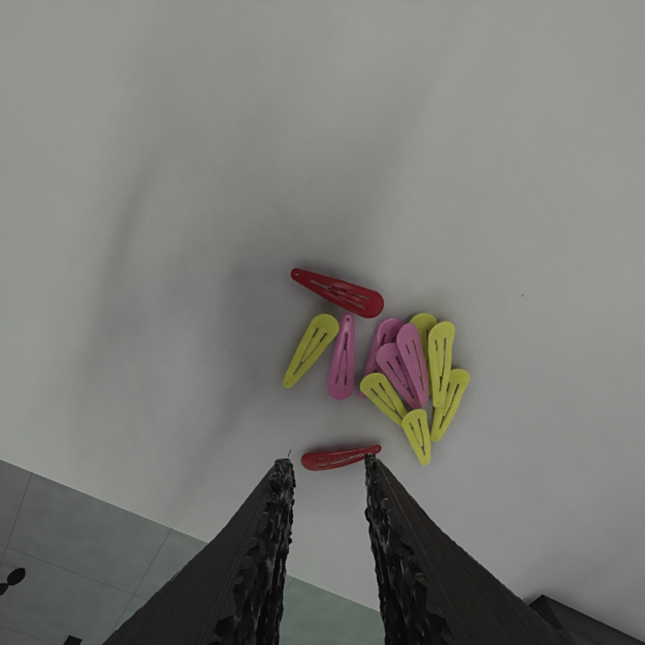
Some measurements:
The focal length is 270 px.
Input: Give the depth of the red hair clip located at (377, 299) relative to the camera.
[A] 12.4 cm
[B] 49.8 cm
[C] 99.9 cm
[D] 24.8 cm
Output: A
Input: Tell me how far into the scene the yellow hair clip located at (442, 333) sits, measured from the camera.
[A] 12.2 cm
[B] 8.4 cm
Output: A
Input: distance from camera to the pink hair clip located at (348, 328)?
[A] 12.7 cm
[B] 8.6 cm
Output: A
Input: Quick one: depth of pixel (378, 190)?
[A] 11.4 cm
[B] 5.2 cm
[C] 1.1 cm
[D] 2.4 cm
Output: A
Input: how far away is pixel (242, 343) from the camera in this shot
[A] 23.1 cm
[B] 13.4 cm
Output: B
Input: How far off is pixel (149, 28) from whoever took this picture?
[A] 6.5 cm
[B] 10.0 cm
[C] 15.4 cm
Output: B
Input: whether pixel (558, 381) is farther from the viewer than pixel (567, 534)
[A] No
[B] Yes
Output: A
